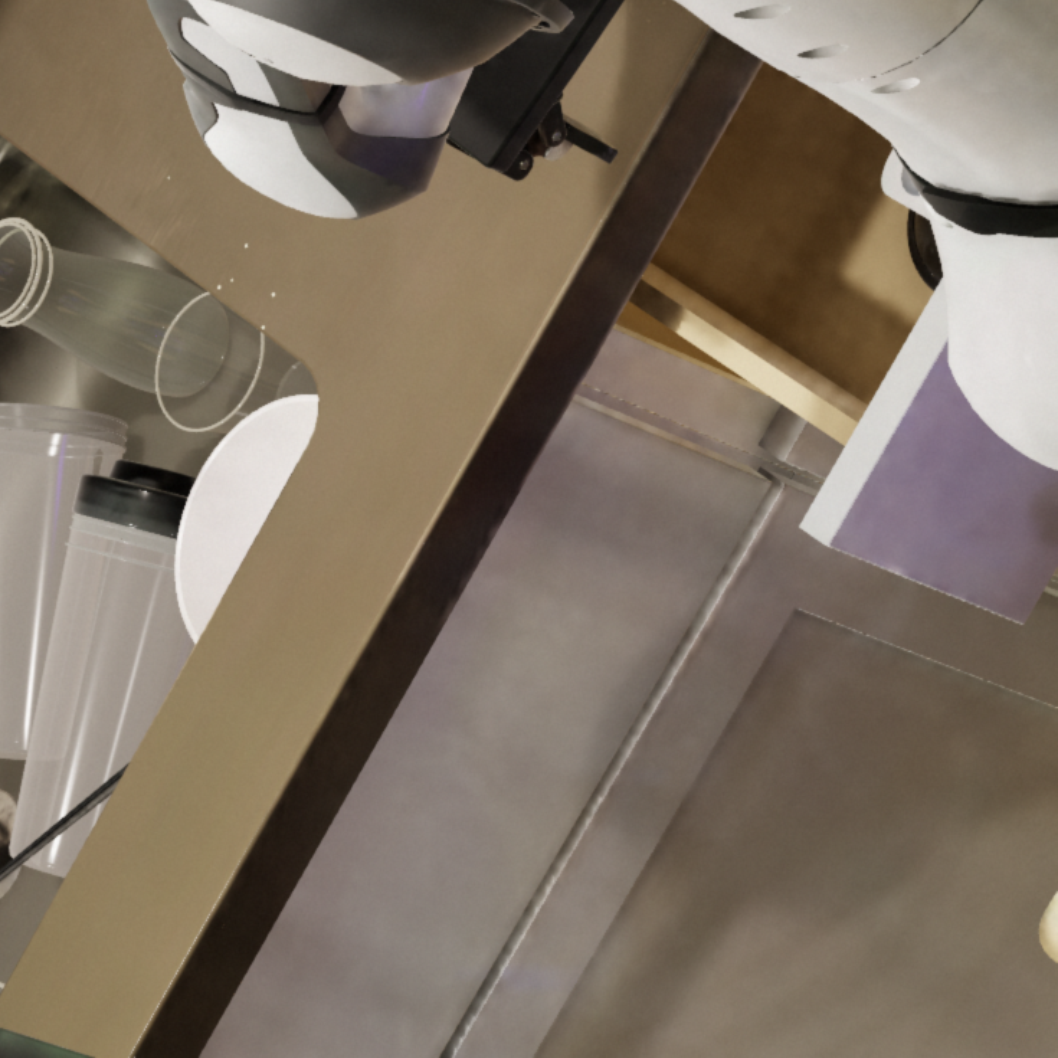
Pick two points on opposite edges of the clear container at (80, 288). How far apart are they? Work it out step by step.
Real span ≈ 5.3 cm
Endpoints: (56, 345), (95, 256)
Span in the image = √((95 − 56)² + (345 − 256)²) = 97 px
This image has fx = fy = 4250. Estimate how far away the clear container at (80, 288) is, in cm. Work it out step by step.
Depth = focal length × real span / span in the image = 4250 × 5.3 / 97 = 232.2 cm
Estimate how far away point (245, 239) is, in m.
2.093
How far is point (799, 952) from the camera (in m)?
2.286
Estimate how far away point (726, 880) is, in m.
2.221
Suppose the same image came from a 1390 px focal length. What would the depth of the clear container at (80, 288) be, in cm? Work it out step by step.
Depth = focal length × real span / span in the image = 1390 × 5.3 / 97 = 75.9 cm
